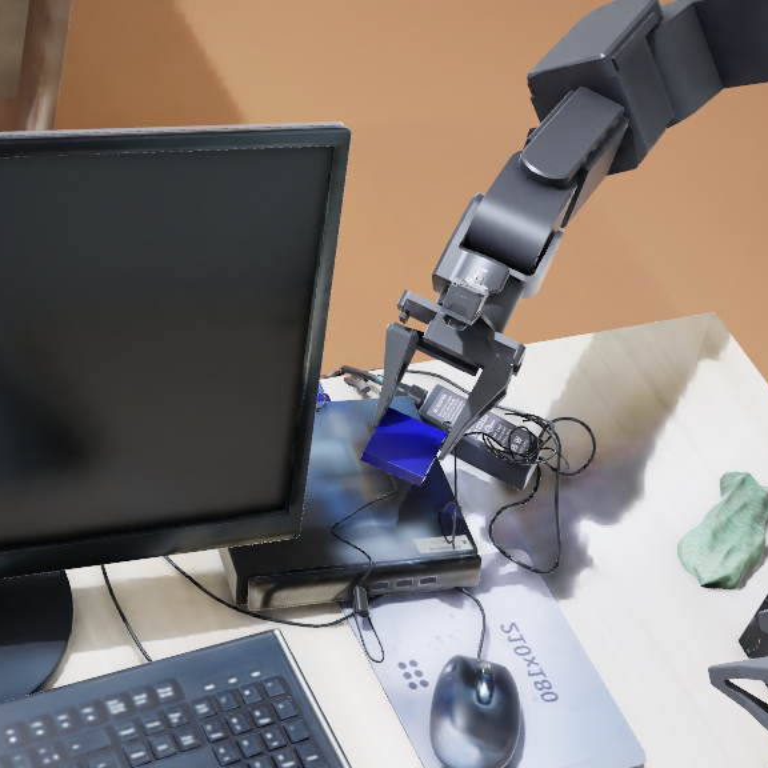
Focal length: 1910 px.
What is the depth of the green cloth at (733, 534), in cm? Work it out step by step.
Physical span: about 6.0 cm
Opposite edges: (704, 515), (762, 553)
Apparent span = sqrt((762 - 704)^2 + (553 - 515)^2) = 69 px
Depth = focal length * physical span / apparent span = 1910 * 6.0 / 69 = 166.1 cm
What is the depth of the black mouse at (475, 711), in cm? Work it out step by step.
Physical span: about 6.8 cm
Opposite edges: (429, 711), (520, 711)
Apparent span = 520 - 429 = 91 px
Depth = focal length * physical span / apparent span = 1910 * 6.8 / 91 = 142.7 cm
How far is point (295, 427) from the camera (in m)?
1.375
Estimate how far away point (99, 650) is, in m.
1.385
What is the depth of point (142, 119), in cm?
299.0
